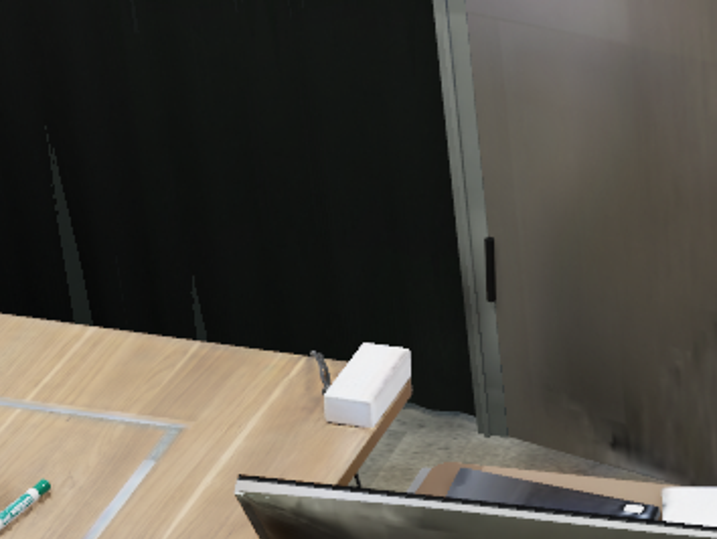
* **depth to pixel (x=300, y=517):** 11 ft.
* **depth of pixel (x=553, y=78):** 17 ft.
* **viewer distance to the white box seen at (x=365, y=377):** 14 ft.
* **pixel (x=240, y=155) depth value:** 19 ft.
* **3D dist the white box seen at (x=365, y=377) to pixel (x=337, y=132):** 5 ft.
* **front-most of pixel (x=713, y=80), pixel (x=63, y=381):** Pixel (x=63, y=381).
